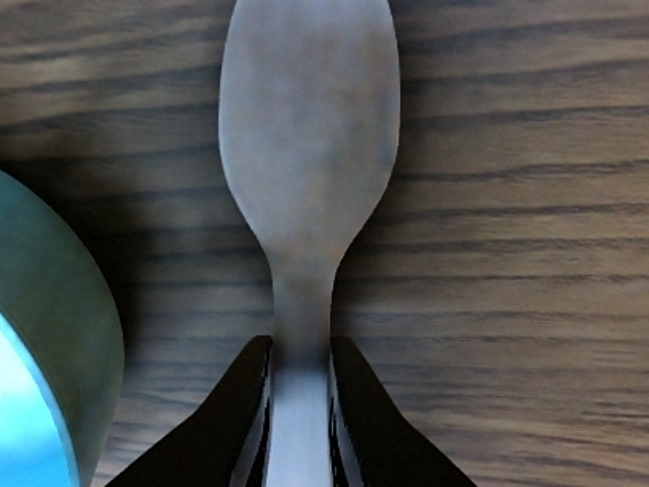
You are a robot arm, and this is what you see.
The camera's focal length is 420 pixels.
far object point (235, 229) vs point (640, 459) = point (640, 459)
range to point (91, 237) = 4.1 inches
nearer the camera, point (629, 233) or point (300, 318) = point (300, 318)
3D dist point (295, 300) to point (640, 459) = 4.7 inches
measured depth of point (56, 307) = 2.9 inches
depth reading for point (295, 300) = 3.3 inches
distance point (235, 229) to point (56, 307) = 1.7 inches
